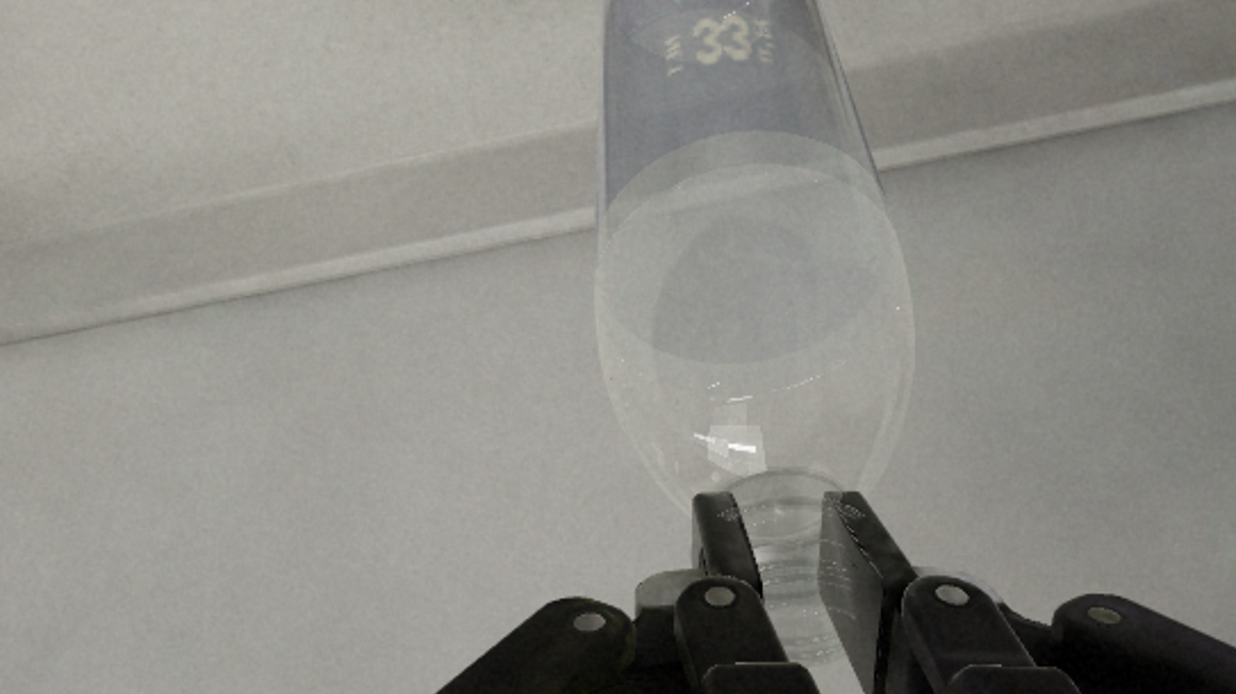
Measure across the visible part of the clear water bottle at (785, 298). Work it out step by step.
Physical size ≈ 6.5 cm
Edges: (594, 298), (909, 298)
Size in pixels = 909 − 594 = 315 px
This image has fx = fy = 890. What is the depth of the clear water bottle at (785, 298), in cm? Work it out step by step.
Distance from the camera = focal length × physical size / size in pixels = 890 × 6.5 / 315 = 18.4 cm
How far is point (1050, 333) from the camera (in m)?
0.41
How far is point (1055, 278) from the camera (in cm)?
43.6
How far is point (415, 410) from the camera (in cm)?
47.4
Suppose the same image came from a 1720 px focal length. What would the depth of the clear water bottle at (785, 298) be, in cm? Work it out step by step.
Distance from the camera = focal length × physical size / size in pixels = 1720 × 6.5 / 315 = 35.5 cm
